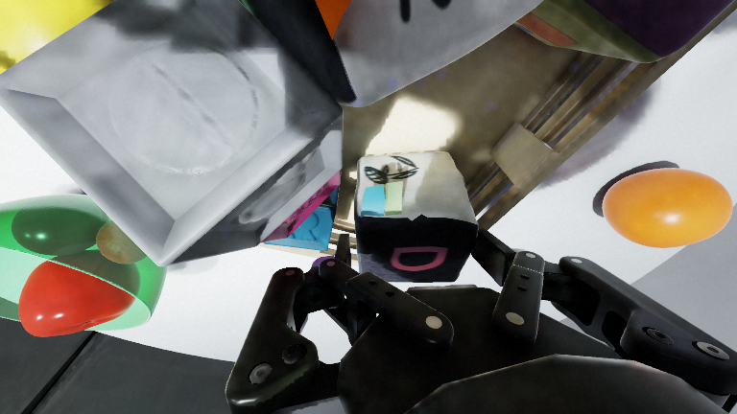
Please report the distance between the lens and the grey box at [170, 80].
Around 5.4 centimeters.
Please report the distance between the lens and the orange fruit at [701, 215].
Around 17.2 centimeters.
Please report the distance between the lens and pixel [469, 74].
Around 15.5 centimeters.
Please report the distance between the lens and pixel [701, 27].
Around 7.5 centimeters.
